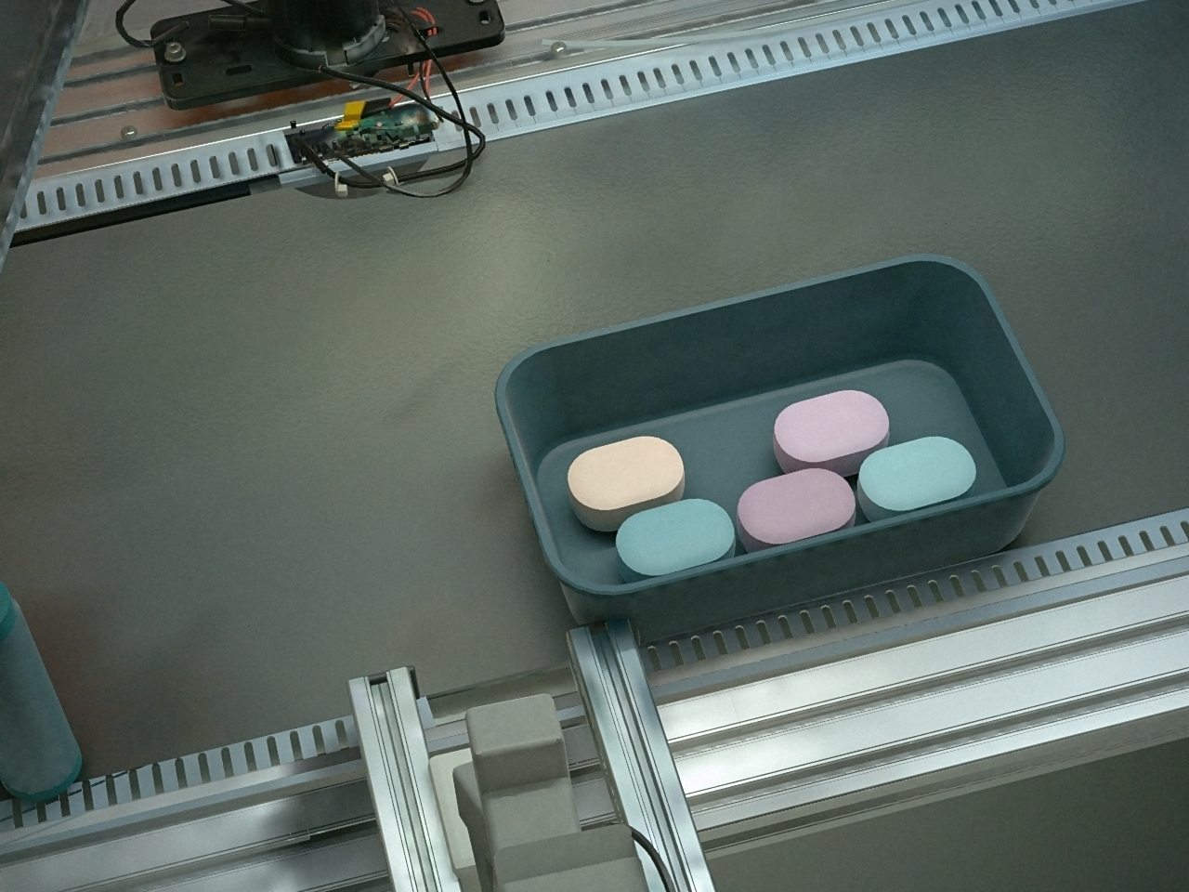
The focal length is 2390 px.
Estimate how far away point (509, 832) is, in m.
0.87
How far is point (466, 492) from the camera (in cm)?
121.8
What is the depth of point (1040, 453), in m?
1.16
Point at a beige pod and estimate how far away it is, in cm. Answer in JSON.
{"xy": [652, 478], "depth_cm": 117.9}
